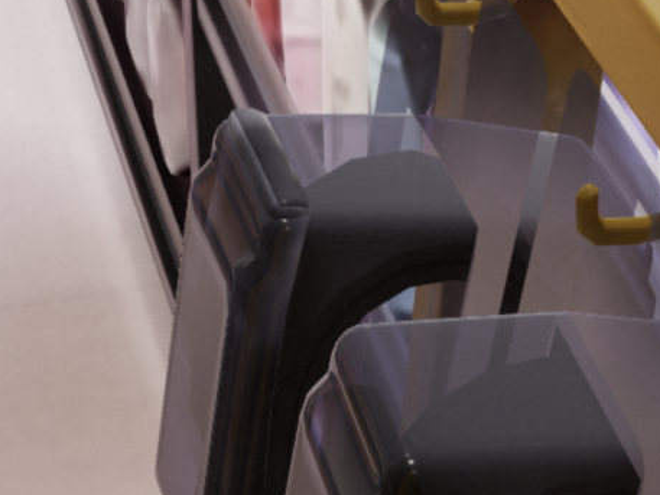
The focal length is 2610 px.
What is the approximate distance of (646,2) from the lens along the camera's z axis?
42.7cm

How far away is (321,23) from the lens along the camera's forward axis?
150.3 centimetres

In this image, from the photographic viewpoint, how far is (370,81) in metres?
1.353

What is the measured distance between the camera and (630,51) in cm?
42.9

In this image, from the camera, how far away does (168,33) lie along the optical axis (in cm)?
219.1

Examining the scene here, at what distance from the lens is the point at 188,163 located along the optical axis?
7.326ft

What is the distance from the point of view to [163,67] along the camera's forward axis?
2.188 meters
